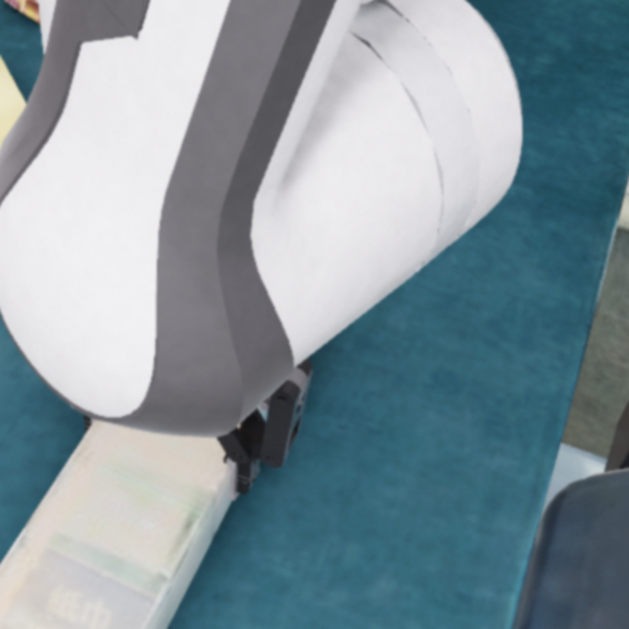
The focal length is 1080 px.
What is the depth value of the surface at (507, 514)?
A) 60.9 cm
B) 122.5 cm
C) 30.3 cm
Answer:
A
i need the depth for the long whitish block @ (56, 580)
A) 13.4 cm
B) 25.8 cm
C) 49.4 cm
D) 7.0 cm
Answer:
C
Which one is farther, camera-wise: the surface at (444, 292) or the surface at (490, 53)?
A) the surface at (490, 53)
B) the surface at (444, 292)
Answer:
B
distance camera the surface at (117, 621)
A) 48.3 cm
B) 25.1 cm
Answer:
A
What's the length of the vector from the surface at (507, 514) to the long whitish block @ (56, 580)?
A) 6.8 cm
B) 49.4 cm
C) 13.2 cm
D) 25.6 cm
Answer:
D
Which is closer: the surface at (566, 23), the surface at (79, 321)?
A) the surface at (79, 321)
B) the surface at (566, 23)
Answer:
A
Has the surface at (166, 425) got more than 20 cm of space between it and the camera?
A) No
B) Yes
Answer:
B
